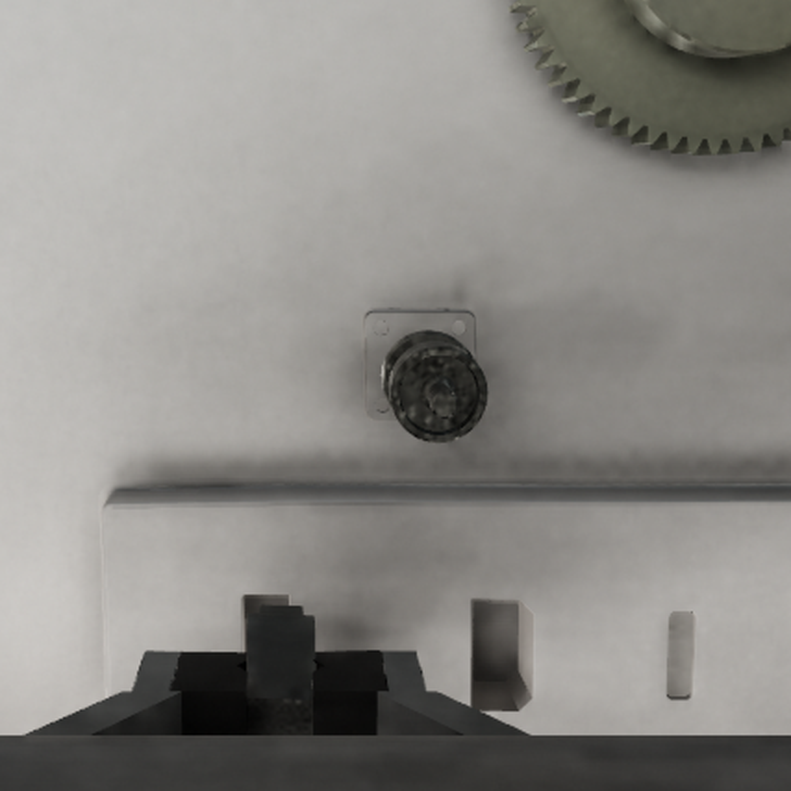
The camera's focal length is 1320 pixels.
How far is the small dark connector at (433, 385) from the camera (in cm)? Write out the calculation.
True size ≈ 1.3 cm
Endpoints: (394, 412), (473, 359)
Size in pixels = √((473 - 394)² + (412 - 359)²) = 95 px
Depth = focal length × true size / size in pixels = 1320 × 1.3 / 95 = 18.1 cm
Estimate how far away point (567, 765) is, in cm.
12.4
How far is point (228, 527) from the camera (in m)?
0.204
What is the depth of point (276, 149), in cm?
20.5
